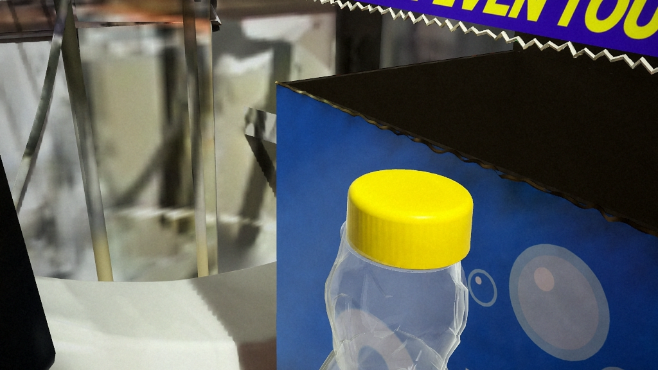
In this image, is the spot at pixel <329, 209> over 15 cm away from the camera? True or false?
true
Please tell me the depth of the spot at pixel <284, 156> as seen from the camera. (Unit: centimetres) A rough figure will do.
I'd estimate 31 cm.
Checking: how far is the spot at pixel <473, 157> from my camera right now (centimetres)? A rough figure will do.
23 cm from the camera.
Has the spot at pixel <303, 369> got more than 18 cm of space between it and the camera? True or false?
true
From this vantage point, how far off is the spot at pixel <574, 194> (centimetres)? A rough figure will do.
That's 38 cm.
